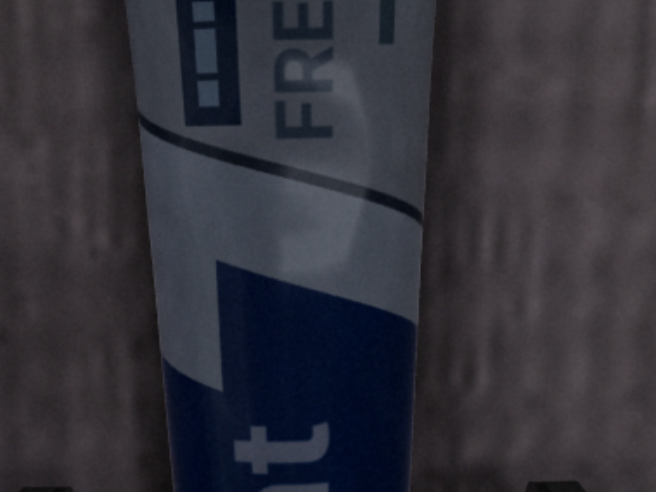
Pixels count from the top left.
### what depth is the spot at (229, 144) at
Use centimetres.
About 13.5 cm.

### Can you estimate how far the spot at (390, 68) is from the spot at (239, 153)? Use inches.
About 0.9 in.

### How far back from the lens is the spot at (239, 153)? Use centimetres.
About 13.5 cm.

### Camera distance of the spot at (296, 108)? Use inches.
About 5.3 in.

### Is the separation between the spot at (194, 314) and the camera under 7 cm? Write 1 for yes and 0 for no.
0

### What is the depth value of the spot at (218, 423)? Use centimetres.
About 13.7 cm.

